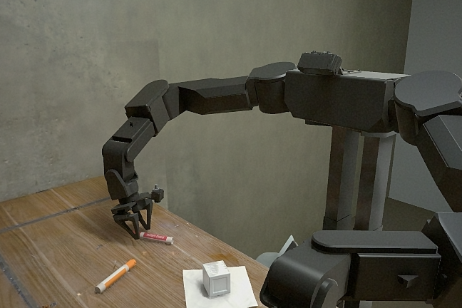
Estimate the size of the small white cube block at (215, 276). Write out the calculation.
Actual size ≈ 6.9 cm
Edges: (213, 262), (219, 295)
Size in pixels = √((219 - 213)² + (295 - 262)²) = 34 px
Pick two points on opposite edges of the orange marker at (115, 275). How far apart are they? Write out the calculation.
Actual size ≈ 9.5 cm
Edges: (96, 291), (128, 265)
Size in pixels = √((128 - 96)² + (291 - 265)²) = 41 px
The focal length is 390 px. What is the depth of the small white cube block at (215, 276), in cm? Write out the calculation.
Distance from the camera = focal length · actual size / size in pixels = 390 · 6.9 / 34 = 79.1 cm
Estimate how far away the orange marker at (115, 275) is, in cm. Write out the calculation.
Distance from the camera = focal length · actual size / size in pixels = 390 · 9.5 / 41 = 90.4 cm
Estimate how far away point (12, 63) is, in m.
1.267
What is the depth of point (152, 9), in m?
1.552
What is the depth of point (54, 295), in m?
0.859
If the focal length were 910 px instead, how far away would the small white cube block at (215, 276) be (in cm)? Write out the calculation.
Distance from the camera = focal length · actual size / size in pixels = 910 · 6.9 / 34 = 184.7 cm
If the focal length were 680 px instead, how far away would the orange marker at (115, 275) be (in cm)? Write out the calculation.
Distance from the camera = focal length · actual size / size in pixels = 680 · 9.5 / 41 = 157.6 cm
